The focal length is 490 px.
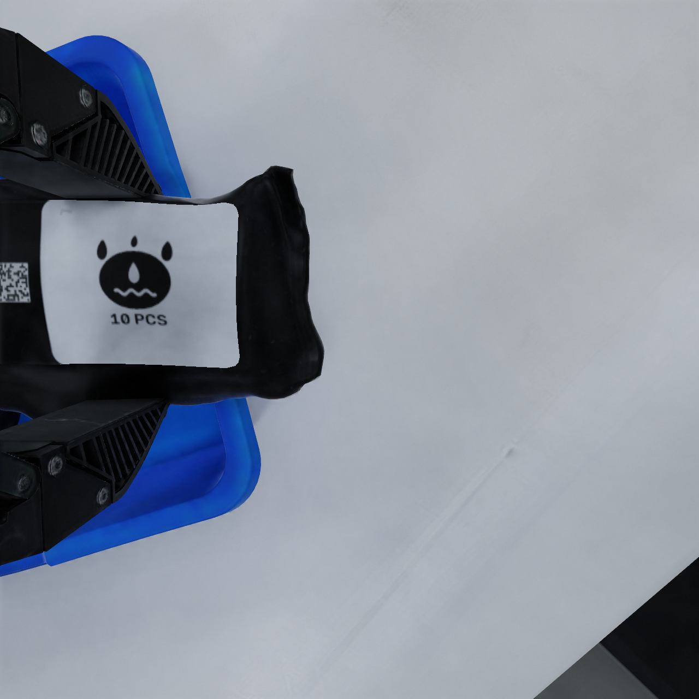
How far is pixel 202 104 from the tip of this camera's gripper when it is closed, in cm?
18.2

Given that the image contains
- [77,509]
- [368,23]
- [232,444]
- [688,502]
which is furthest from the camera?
[368,23]

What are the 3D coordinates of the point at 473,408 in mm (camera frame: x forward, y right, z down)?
(284, 73, 35)

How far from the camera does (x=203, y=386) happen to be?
173 millimetres

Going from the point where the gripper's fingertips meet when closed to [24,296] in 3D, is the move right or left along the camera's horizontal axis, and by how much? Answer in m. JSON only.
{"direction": "left", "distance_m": 0.028}

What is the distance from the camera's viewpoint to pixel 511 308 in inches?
11.06

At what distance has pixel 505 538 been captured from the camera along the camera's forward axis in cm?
28.2

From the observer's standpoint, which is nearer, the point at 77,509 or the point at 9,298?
the point at 77,509

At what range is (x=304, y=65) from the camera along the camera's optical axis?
0.297 metres

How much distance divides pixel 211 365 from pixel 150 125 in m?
0.135

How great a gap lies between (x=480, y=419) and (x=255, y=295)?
0.174 m

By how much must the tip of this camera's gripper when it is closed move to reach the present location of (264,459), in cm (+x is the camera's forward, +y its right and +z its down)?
(11.5, 2.6, 8.6)

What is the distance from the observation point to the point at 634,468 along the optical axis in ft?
0.893

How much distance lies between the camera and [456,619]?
28.7 cm

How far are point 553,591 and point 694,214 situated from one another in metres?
0.225

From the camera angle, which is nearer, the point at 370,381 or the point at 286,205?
the point at 286,205

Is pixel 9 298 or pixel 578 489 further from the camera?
pixel 578 489

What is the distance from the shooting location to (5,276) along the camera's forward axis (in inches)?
6.31

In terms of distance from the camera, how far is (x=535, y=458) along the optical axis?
0.918ft

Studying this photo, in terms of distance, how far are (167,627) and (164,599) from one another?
1.8cm

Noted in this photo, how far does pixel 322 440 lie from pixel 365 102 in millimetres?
205

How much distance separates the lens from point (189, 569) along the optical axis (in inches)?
12.22

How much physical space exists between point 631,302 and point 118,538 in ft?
0.963

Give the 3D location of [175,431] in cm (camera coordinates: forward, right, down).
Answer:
(30.8, -11.0, 5.2)

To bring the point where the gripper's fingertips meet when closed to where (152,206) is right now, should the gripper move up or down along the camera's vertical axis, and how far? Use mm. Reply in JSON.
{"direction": "up", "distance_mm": 28}

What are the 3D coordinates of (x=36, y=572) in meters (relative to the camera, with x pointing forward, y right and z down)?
(0.326, -0.210, 0.150)

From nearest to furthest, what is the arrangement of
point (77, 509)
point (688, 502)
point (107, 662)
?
point (77, 509) < point (688, 502) < point (107, 662)
